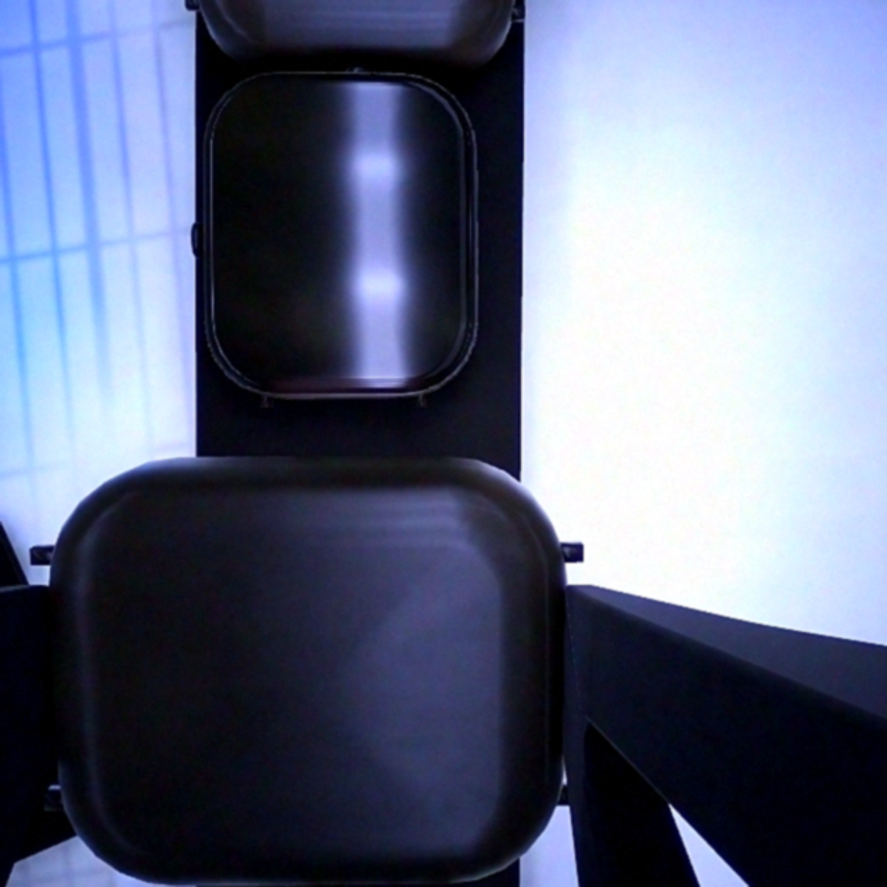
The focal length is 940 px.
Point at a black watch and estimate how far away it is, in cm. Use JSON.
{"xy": [417, 677], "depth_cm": 8.4}
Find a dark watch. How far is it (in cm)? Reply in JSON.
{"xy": [362, 172], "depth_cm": 13.8}
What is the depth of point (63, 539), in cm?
8.4
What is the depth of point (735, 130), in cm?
15.4
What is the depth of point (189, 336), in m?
0.153
